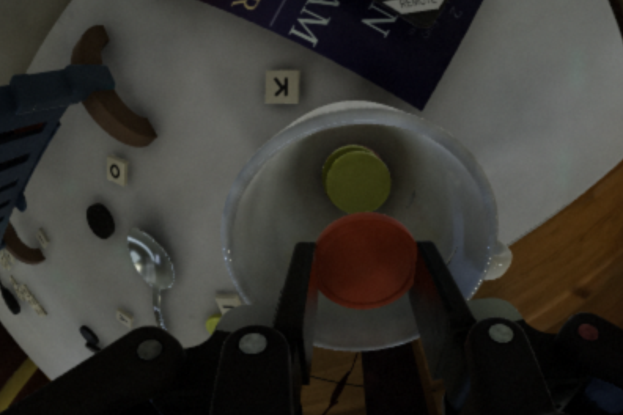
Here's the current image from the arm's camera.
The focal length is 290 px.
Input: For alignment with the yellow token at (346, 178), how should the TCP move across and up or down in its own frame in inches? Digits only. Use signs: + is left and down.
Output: 0.2, -0.5
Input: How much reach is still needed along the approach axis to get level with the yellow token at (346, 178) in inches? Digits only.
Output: 2.4
